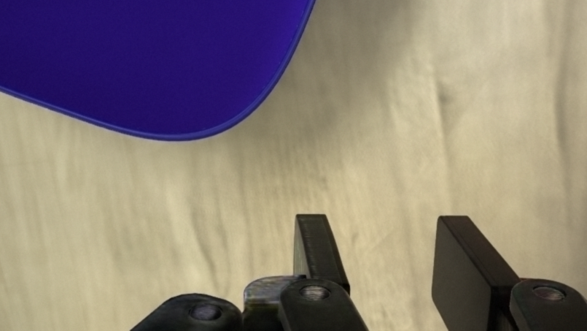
Relative to the jaws, the side-to-side position of the spot at pixel x=197, y=88 is 5 cm to the left.
Along where the gripper points, the separation between its tips and the spot at pixel x=197, y=88 is 10 cm.
